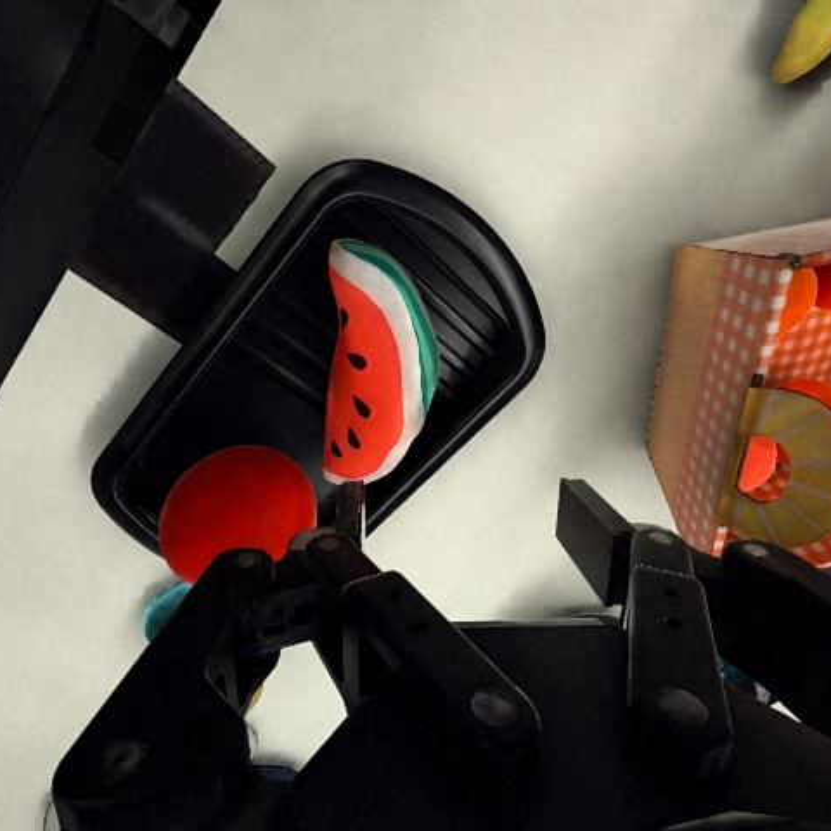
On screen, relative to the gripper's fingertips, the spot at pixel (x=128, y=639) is lower.
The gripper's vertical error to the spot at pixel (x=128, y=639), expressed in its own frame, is 185 mm down.
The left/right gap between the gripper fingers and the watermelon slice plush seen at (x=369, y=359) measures 30 mm left.
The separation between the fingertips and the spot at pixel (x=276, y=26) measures 205 mm.
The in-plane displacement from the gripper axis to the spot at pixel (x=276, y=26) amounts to 68 mm left and 172 mm up.
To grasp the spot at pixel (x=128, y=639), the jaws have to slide left.
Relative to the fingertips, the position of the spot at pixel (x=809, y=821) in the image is lower.
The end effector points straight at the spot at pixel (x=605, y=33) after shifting 76 mm right and 177 mm up.
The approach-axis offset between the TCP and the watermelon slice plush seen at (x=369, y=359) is 78 mm.
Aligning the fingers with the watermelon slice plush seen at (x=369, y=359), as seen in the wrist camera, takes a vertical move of 35 mm up.
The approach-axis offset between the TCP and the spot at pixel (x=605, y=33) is 104 mm.
